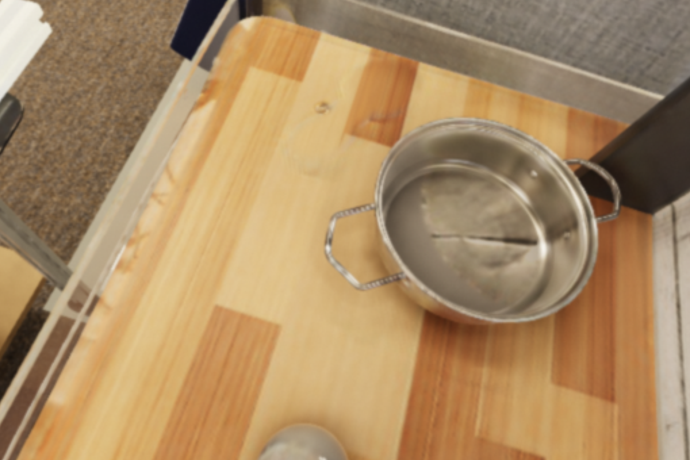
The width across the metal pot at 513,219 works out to 3.9 in.
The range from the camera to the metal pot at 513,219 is 9.5 in.
